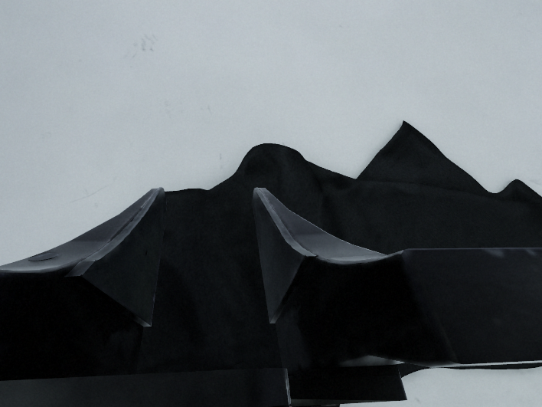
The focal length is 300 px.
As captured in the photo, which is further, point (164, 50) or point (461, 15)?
point (461, 15)

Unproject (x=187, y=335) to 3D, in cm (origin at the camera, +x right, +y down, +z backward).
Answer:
(-5.4, 8.3, -18.9)

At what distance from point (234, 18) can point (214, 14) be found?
2.4 cm

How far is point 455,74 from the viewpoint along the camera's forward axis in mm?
403

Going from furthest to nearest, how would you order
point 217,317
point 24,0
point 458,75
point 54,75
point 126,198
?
point 458,75, point 24,0, point 54,75, point 126,198, point 217,317

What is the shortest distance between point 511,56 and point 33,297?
0.586 metres

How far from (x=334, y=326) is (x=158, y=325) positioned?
0.529 ft

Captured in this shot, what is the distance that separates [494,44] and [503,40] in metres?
0.023

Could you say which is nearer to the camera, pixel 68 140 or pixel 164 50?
pixel 68 140

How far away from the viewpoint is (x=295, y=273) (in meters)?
0.079

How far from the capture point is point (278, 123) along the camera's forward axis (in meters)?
0.305

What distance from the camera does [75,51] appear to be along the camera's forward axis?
27.9 cm

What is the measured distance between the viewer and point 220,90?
0.998 feet

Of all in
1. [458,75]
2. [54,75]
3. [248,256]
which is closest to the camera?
[248,256]

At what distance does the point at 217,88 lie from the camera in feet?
0.998

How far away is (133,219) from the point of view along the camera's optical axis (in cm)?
10.0

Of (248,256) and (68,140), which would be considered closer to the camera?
(248,256)

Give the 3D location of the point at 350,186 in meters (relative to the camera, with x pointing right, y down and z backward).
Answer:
(0.067, -0.015, -0.272)

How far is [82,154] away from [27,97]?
0.081 meters

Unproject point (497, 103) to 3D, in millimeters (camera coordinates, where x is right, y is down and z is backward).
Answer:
(272, -123, -398)

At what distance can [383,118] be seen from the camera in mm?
343

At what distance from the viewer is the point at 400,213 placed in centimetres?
27.8

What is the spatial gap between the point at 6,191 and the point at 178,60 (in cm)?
20.2
